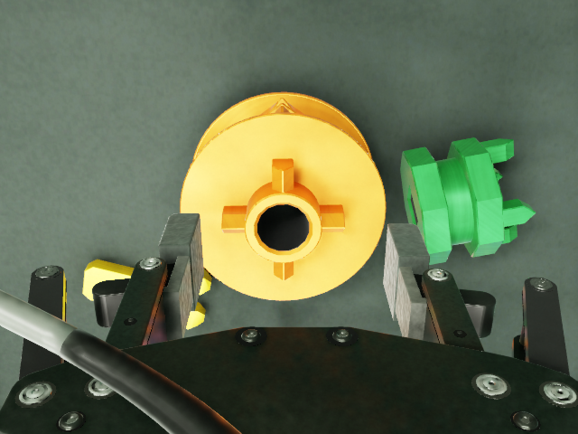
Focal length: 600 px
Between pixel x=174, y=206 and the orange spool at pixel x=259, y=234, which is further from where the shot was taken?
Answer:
Pixel x=174, y=206.
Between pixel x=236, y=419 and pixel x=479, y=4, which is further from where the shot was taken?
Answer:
Pixel x=479, y=4.
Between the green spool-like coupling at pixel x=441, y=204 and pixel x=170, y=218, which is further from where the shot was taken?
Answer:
The green spool-like coupling at pixel x=441, y=204.
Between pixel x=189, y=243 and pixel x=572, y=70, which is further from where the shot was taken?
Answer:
Pixel x=572, y=70.
